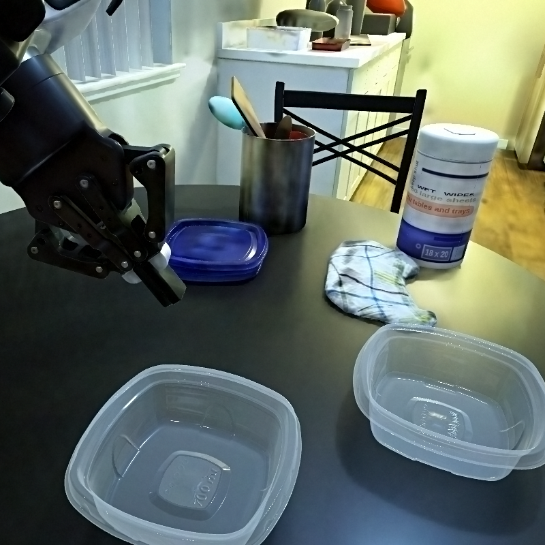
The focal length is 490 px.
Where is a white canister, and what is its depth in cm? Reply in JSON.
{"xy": [435, 239], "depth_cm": 76.3}
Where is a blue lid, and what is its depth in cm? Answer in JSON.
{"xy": [231, 243], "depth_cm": 79.2}
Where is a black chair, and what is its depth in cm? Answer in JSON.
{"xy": [368, 100], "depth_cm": 156.9}
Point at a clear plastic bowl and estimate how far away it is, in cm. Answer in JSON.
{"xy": [474, 390], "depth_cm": 53.5}
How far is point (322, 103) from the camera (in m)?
1.592
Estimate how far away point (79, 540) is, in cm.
38.4
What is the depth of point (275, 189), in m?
0.843
